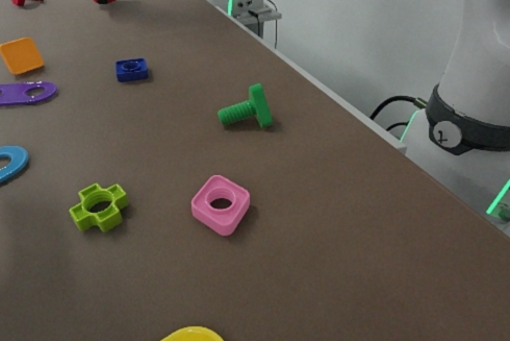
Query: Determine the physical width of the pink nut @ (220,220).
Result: The pink nut @ (220,220) is roughly 45 mm across.
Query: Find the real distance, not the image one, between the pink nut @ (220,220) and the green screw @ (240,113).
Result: A string stretched from the pink nut @ (220,220) to the green screw @ (240,113) would measure 145 mm.
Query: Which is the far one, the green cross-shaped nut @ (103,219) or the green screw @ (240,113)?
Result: In this photo, of the green cross-shaped nut @ (103,219) and the green screw @ (240,113), the more distant one is the green screw.
